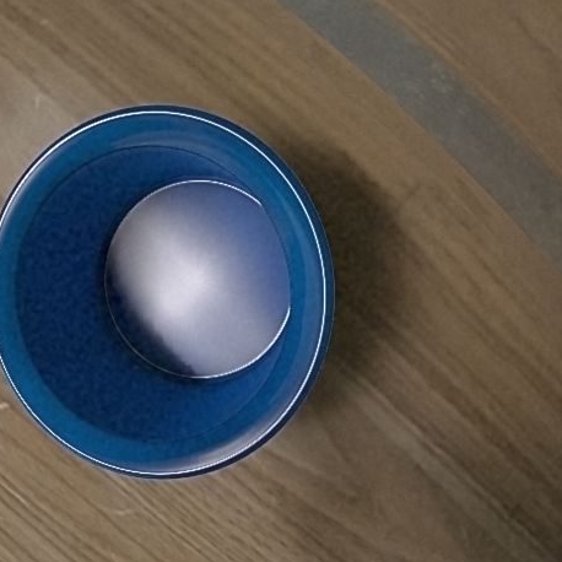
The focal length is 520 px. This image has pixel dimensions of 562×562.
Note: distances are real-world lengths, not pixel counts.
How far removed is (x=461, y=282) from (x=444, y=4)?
85 mm

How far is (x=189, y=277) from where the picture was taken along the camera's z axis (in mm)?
151

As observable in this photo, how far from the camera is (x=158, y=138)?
4.13 inches

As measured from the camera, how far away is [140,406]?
0.131 m

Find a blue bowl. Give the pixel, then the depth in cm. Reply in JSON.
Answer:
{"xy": [128, 223], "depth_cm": 15.2}

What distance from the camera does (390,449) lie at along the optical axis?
150 millimetres

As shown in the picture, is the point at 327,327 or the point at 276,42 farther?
the point at 276,42

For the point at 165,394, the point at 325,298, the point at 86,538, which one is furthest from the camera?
the point at 86,538

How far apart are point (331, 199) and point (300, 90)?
0.110ft

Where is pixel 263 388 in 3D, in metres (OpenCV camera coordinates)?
(-0.004, 0.022, 0.107)

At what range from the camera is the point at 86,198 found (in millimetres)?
126

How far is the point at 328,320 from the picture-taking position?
4.05 inches

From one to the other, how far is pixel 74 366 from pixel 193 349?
0.122 ft

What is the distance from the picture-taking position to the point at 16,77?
155 mm

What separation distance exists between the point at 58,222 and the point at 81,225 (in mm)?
12

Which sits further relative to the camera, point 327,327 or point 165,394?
point 165,394

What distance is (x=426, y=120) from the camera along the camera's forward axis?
0.462 feet

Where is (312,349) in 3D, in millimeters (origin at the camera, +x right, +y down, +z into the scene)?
(6, 14, 104)
